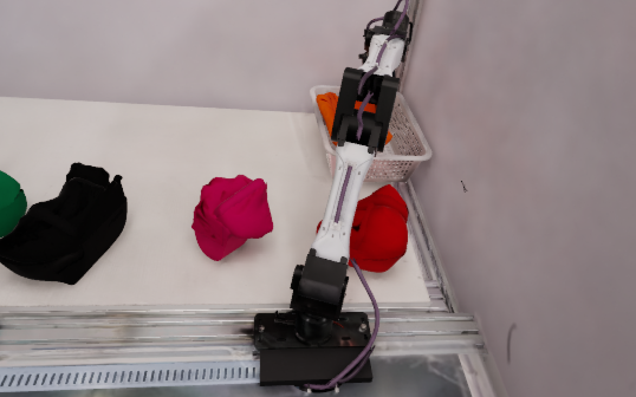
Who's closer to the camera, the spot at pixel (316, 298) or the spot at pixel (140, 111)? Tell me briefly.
The spot at pixel (316, 298), by the look of it.

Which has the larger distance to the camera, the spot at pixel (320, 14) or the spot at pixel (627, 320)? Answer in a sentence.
The spot at pixel (320, 14), it's more distant.

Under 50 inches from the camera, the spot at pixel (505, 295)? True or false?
true

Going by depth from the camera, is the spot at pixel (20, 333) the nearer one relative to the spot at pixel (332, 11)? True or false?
true

